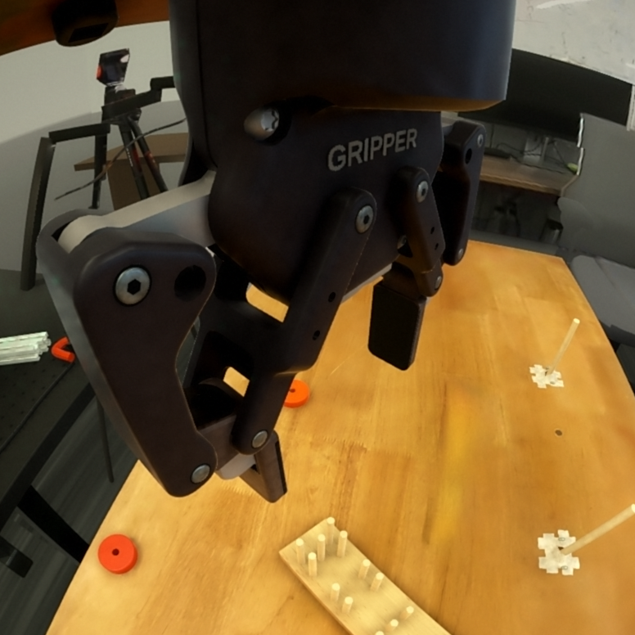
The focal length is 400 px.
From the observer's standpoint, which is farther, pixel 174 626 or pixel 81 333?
pixel 174 626

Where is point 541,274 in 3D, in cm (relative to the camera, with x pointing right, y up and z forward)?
(44.0, 9.0, 70.1)

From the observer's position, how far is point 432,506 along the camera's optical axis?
32.6 centimetres

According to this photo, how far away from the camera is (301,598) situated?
259mm

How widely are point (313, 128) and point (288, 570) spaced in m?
0.320

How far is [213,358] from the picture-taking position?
0.341 ft

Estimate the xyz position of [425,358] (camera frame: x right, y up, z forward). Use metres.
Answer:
(0.138, -0.051, 0.498)

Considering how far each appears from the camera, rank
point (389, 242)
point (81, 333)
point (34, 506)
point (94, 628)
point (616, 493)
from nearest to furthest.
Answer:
point (81, 333)
point (389, 242)
point (94, 628)
point (616, 493)
point (34, 506)

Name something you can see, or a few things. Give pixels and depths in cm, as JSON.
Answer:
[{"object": "wooden peg board", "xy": [374, 623], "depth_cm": 23.2}]

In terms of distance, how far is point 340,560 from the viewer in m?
0.277

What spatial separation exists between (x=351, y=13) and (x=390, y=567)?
1.135 ft

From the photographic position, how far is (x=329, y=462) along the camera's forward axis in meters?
0.370

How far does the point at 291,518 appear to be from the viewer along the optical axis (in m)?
0.320

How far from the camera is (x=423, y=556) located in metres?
0.286

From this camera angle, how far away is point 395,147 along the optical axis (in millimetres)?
90

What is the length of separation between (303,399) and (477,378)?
0.714ft

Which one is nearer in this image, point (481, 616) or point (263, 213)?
point (263, 213)

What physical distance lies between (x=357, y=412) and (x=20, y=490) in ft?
1.249
